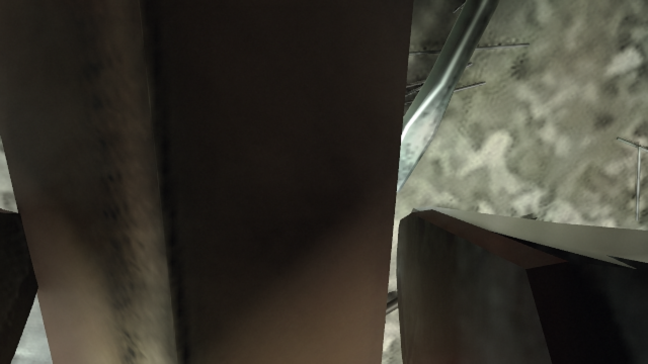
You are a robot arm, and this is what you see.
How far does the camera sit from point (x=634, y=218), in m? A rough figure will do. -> 0.16 m
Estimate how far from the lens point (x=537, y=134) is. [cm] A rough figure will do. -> 14 cm
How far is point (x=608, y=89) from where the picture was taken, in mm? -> 139 mm
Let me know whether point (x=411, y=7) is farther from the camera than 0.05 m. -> yes
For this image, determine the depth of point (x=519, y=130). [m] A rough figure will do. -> 0.14 m
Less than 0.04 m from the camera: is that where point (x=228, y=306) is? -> no
